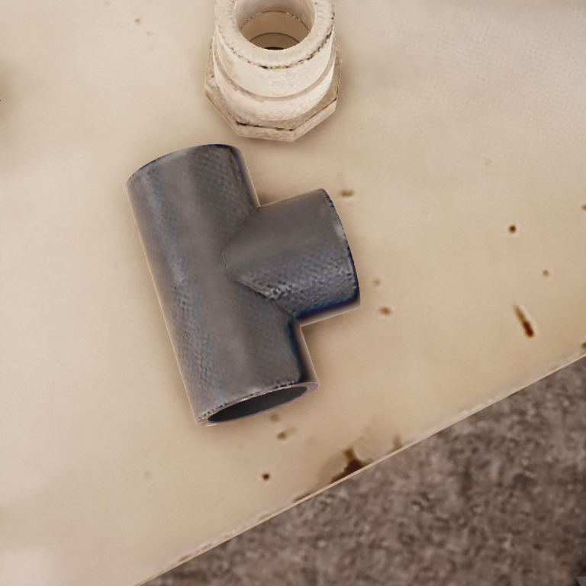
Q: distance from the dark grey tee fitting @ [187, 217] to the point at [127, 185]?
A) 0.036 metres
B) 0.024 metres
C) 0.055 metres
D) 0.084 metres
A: B) 0.024 metres
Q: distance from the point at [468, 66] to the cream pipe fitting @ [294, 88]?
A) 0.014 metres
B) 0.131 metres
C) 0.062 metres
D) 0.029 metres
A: C) 0.062 metres
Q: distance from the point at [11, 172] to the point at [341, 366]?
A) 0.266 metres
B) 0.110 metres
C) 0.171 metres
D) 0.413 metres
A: B) 0.110 metres
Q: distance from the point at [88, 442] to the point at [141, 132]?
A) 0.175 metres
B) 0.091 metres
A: B) 0.091 metres
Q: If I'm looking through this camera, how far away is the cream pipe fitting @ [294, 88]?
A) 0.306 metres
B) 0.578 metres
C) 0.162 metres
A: A) 0.306 metres
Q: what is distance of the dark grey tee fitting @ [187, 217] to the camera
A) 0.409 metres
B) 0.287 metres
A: B) 0.287 metres
